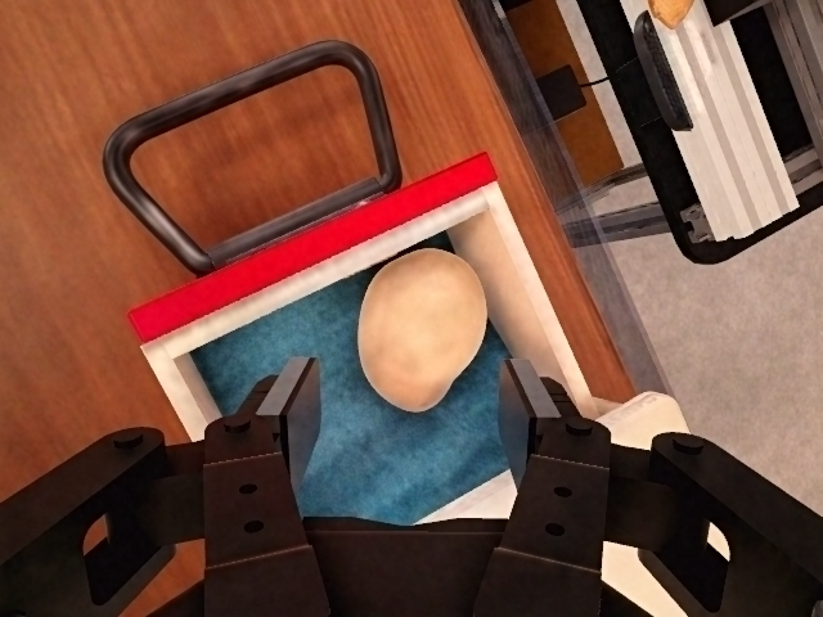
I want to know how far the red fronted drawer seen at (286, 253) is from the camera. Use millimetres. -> about 161 mm
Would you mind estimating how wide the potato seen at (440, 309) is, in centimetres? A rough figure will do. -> about 4 cm
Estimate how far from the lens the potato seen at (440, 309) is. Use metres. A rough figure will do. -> about 0.18 m
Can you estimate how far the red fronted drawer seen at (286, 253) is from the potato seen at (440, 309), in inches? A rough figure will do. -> about 2 in
